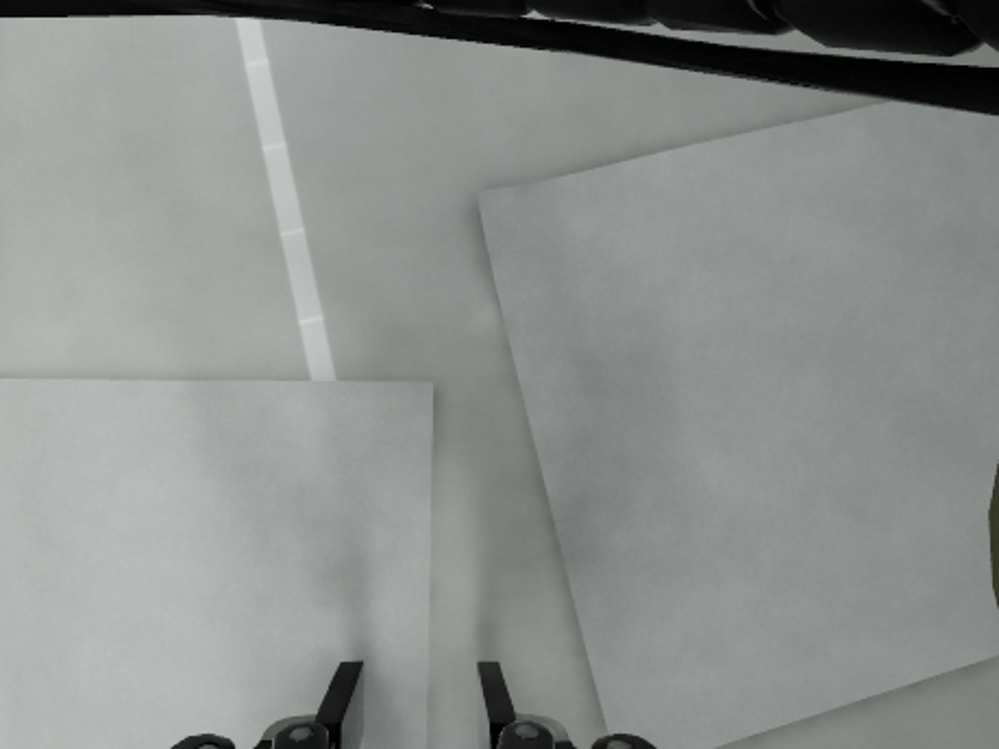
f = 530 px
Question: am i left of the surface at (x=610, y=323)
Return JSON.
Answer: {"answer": true}

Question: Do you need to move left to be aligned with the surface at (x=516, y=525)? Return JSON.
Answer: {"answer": false}

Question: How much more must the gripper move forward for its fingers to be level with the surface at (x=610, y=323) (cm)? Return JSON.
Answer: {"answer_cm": 1.5}

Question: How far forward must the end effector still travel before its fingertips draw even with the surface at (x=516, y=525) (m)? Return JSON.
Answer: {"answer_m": 0.016}

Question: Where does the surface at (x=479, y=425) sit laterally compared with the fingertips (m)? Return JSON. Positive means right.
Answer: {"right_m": 0.020}

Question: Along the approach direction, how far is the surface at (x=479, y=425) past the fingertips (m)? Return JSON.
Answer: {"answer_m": 0.016}

